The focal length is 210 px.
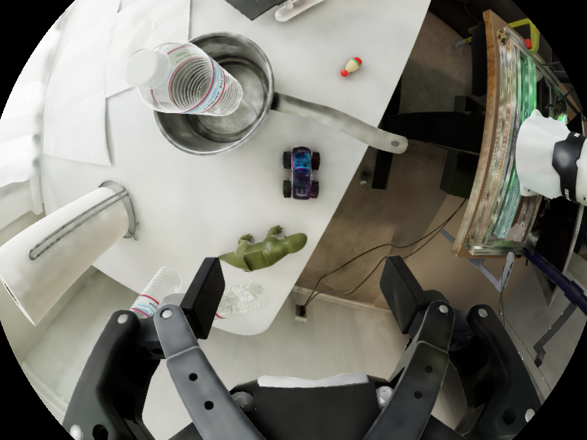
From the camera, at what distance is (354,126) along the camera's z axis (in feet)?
0.668

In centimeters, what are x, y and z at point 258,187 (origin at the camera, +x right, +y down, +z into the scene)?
(-5.4, -5.1, 32.9)

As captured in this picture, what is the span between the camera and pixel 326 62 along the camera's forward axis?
0.808 feet

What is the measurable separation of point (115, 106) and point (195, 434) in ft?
1.513

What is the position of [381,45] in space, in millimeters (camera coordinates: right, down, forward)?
(133, -265, 228)

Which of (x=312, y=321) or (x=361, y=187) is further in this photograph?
(x=312, y=321)

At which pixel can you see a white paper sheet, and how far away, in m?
(85, 131), 0.259 m

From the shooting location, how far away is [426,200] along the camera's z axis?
111.7 centimetres

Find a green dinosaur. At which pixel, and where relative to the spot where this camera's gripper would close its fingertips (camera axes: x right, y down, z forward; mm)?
(259, 259), offset (-58, 40, 204)

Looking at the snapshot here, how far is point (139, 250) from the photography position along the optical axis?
38.6cm

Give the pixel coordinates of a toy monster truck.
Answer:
(301, 173)

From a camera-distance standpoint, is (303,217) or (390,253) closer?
(303,217)

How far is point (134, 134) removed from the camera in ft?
0.927

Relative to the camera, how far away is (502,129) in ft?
0.817

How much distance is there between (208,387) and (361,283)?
1467 mm

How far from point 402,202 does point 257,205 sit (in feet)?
3.432

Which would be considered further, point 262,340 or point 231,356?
point 262,340

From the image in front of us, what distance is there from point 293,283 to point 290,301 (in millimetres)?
975

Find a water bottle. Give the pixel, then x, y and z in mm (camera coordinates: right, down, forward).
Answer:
(199, 74), at (-68, -106, 119)

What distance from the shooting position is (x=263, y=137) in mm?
296

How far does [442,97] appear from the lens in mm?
851
